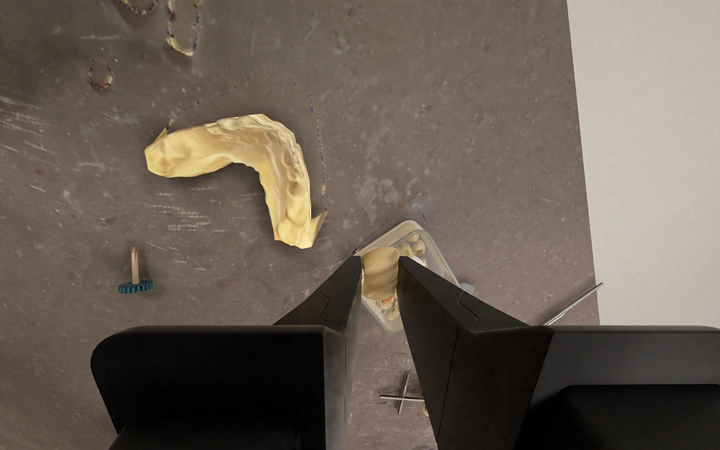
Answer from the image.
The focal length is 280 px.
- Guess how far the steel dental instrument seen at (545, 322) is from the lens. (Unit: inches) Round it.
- 8 in
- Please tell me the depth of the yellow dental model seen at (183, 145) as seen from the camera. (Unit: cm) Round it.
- 10 cm
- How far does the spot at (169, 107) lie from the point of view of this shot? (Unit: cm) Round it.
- 12 cm
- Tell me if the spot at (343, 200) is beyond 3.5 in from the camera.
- yes
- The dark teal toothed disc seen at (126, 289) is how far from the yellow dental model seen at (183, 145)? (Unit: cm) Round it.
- 8 cm
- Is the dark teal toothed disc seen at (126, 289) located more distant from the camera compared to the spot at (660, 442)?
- yes
